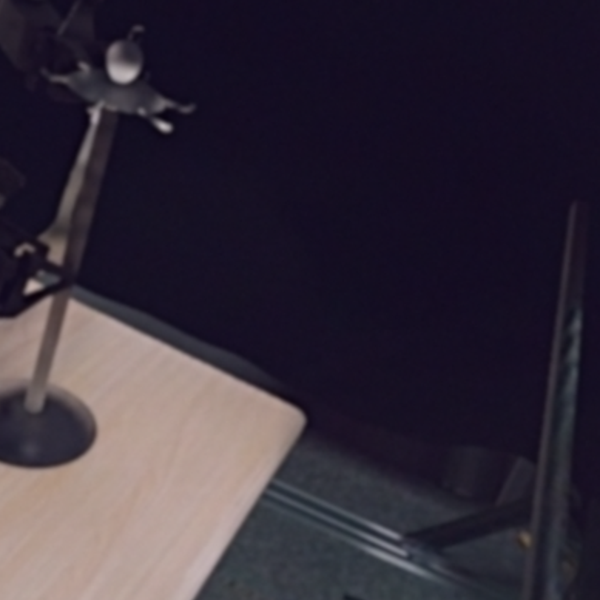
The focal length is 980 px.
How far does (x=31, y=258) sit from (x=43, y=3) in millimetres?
449

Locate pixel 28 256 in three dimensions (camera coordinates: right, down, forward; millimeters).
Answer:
(-252, -41, 914)

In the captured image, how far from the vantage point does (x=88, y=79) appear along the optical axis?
2.907 ft

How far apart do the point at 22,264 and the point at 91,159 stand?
11.7 centimetres

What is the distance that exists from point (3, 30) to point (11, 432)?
48.4 cm

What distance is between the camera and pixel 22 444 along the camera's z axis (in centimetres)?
103.6

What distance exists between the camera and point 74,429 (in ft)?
3.54

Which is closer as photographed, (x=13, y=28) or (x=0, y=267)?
(x=0, y=267)

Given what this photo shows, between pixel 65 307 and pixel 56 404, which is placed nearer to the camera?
pixel 65 307

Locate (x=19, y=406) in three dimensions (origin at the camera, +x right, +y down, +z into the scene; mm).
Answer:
(-301, 111, 1072)

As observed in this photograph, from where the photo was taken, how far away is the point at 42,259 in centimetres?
92.8

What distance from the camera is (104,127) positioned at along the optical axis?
0.92 meters

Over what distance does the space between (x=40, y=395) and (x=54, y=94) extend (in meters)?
0.34

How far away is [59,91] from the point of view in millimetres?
1108

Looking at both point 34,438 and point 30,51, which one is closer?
point 34,438

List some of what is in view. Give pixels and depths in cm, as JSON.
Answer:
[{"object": "pole stand", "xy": [26, 435], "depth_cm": 104.4}]

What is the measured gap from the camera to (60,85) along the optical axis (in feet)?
3.65

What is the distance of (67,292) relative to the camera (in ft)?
3.29
